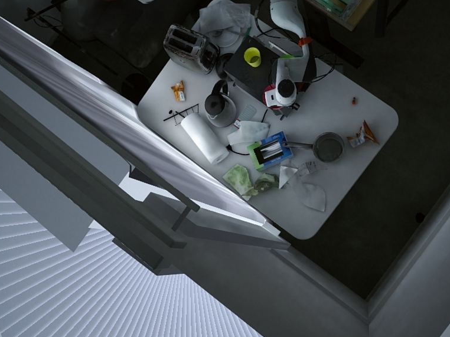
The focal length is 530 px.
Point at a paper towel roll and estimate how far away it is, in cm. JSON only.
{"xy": [211, 141], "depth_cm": 269.6}
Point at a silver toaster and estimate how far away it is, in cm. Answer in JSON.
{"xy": [196, 51], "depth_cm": 266.2}
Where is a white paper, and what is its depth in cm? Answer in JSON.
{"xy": [261, 132], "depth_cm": 273.2}
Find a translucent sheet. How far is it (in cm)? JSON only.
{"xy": [315, 196], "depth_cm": 265.3}
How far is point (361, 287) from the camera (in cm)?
331.1
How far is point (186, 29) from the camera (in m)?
2.68
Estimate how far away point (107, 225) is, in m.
1.07
